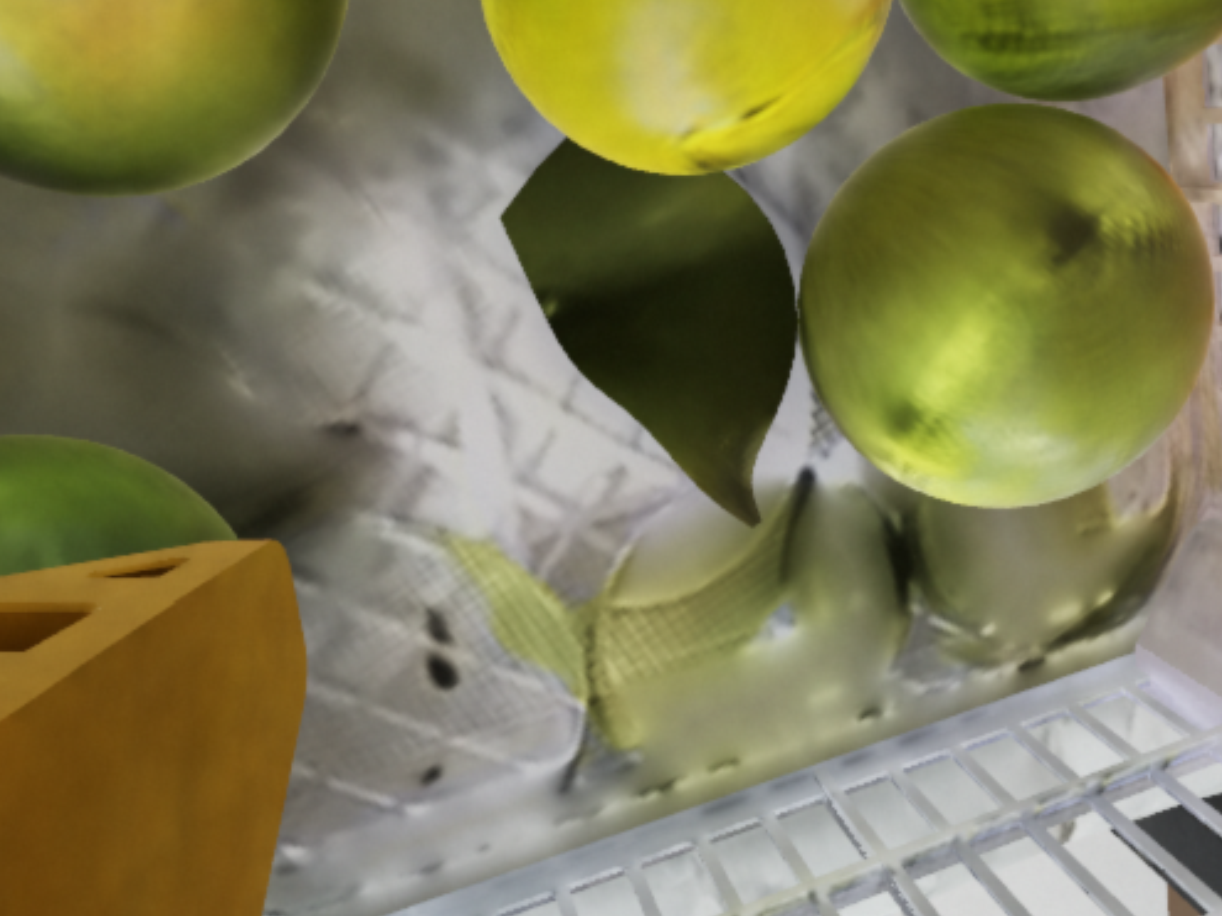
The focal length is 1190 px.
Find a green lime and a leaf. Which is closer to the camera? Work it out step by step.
Green lime: at (1040, 307), depth ≈ 15.4 cm
Leaf: at (667, 327), depth ≈ 20.0 cm
Comparison: 15.4 < 20.0
Closer: green lime
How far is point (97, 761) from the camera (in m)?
0.06
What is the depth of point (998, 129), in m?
0.16
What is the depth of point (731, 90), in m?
0.14
